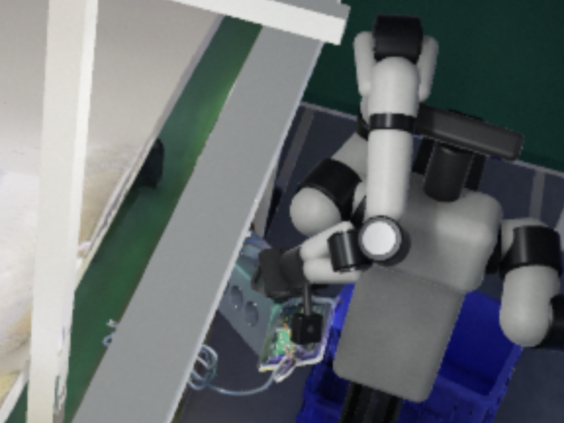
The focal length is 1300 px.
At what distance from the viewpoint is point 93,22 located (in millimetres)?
1410

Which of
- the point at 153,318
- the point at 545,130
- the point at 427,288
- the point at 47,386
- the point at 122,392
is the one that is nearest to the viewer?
the point at 122,392

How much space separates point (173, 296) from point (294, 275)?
826mm

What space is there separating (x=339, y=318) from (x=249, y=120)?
179.3 cm

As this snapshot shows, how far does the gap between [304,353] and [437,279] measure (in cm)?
23.1

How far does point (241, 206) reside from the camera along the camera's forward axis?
43.75 inches

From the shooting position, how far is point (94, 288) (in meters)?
2.393

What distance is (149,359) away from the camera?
3.146 feet

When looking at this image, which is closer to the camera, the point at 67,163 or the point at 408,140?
the point at 67,163

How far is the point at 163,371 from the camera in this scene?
37.50 inches

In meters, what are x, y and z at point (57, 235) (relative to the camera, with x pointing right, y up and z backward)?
(-0.272, -0.030, -1.575)

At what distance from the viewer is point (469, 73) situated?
3.188 metres

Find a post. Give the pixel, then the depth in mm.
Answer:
(65,196), 1533 mm

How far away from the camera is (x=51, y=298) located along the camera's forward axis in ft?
5.393

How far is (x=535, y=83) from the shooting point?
10.513ft

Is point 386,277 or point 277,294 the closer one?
point 277,294

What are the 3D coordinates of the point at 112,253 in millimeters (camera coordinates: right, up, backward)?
(-323, -80, -2474)

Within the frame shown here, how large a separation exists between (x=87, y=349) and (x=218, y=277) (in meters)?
1.284
